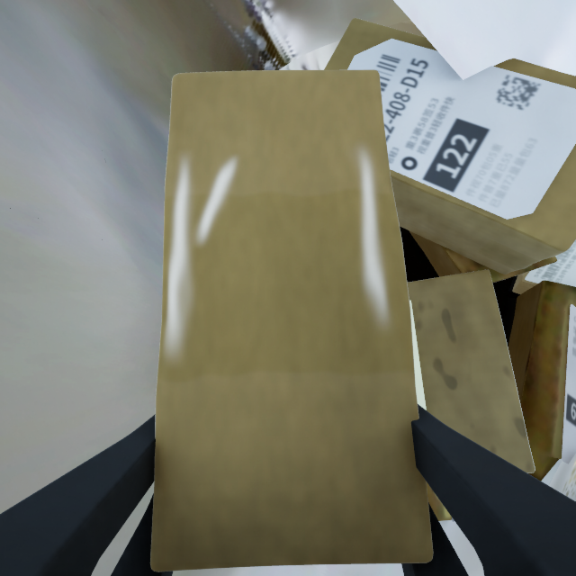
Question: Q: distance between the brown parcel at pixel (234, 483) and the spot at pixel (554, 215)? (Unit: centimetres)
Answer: 18.0 cm

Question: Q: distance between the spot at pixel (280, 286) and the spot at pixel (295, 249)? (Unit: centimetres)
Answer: 1.0 cm

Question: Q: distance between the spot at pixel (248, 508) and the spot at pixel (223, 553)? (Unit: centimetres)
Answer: 1.0 cm

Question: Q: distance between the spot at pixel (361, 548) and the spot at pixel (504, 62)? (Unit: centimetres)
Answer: 21.9 cm

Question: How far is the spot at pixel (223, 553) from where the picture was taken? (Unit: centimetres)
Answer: 7.1 cm

